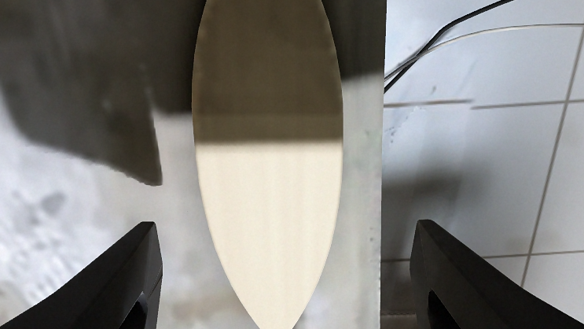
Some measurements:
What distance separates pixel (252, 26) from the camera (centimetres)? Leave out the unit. 10.3
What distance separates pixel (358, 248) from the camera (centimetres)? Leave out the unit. 15.5
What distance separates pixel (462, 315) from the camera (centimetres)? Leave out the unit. 8.8
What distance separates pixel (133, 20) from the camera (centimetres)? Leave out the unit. 10.7
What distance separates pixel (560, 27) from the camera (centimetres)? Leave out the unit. 74.4
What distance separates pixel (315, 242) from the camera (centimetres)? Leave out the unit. 13.4
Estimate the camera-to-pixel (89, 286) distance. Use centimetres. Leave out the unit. 8.3
